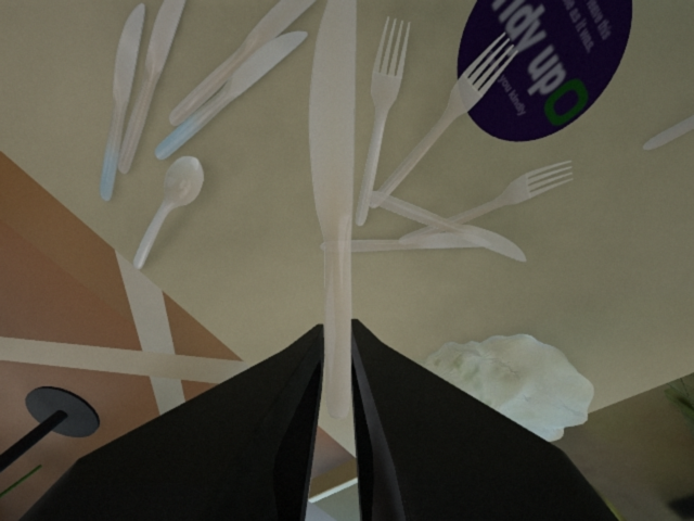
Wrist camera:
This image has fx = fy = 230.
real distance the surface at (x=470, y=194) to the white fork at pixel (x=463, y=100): 3.0 inches
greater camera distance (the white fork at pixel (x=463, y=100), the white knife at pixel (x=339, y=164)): the white fork
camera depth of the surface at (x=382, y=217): 8.7 inches
